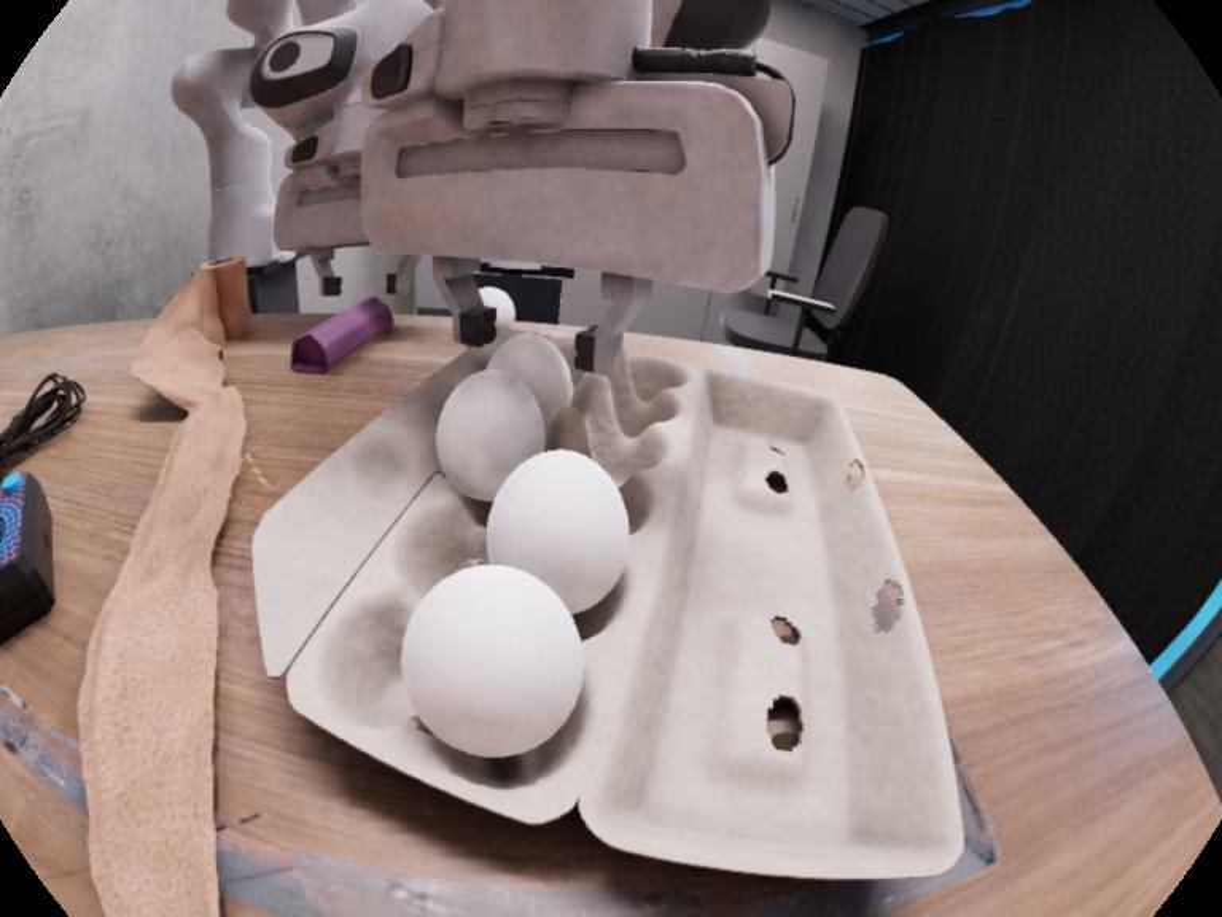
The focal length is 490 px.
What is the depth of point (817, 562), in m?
0.217
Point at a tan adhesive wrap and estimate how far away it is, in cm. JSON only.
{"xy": [172, 674], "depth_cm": 11.1}
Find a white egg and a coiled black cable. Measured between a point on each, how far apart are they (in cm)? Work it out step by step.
White egg: at (495, 417), depth ≈ 17.1 cm
Coiled black cable: at (59, 419), depth ≈ 19.5 cm
Gap in the image plane ≈ 37.1 cm
Depth gap = 19.5 − 17.1 = 2.4 cm
Total distance = √(gap in the image plane² + depth gap²) = √(37.1² + 2.4²) = 37.2 cm
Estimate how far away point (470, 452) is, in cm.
17.3
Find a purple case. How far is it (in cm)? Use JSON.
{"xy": [366, 319], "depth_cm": 37.3}
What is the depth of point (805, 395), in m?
0.311
